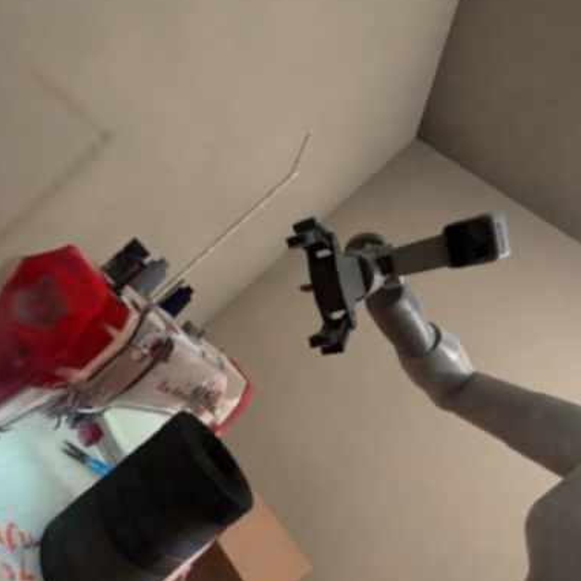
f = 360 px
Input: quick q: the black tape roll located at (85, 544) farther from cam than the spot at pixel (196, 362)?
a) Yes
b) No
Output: b) No
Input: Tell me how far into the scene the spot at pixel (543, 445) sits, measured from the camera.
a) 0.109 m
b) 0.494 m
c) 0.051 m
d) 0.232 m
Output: b) 0.494 m
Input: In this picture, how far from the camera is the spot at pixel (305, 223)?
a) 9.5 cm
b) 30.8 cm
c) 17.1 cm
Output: b) 30.8 cm
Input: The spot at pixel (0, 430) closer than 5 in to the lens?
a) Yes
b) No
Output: b) No
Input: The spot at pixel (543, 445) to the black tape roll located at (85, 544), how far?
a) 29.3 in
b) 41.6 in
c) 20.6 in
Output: c) 20.6 in
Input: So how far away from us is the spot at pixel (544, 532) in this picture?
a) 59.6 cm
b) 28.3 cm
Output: b) 28.3 cm
